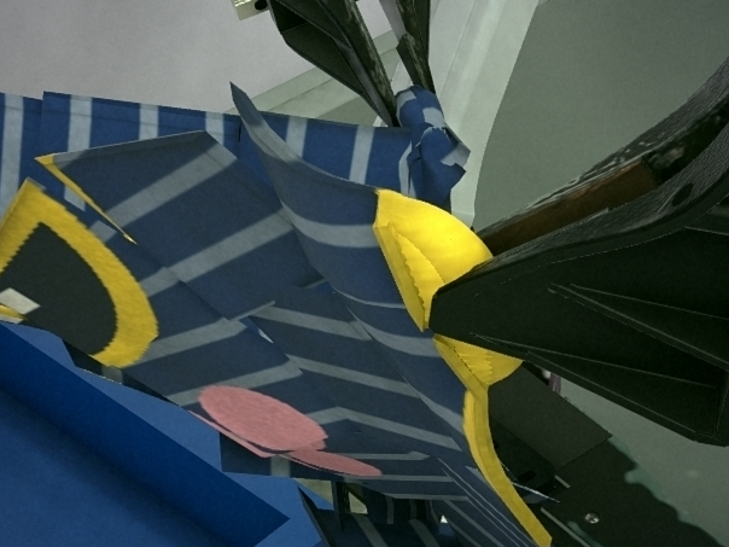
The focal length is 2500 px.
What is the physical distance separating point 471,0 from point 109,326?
0.526 m

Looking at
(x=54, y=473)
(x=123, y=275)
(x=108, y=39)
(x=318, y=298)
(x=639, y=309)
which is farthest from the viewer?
(x=108, y=39)

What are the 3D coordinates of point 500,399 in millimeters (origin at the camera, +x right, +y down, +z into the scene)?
(78, 72, 1430)

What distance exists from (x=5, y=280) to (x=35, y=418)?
2.063ft

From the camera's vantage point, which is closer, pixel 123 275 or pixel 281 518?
pixel 123 275

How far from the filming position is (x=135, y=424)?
1350 millimetres

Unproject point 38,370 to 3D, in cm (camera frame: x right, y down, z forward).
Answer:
(-18.2, 5.4, 139.8)

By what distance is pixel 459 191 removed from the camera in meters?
1.312

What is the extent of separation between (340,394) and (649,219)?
218mm

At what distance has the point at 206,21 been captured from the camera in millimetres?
1605

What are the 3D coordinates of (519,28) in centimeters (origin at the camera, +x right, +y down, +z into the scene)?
(8.2, -12.9, 131.7)

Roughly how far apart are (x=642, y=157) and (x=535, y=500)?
27.2 cm

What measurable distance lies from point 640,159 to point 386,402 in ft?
0.563

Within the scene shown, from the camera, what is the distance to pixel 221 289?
0.745 metres

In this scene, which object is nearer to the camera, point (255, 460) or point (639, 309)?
point (639, 309)

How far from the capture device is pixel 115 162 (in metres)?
0.715

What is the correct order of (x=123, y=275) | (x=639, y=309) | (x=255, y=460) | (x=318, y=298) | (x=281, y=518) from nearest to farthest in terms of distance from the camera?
(x=639, y=309) < (x=318, y=298) < (x=123, y=275) < (x=255, y=460) < (x=281, y=518)

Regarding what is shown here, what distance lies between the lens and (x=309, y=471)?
88.9 centimetres

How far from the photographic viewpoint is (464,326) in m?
0.618

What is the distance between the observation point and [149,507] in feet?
4.491

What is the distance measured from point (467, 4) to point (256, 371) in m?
0.528

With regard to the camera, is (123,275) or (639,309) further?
(123,275)

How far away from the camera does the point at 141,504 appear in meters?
1.371
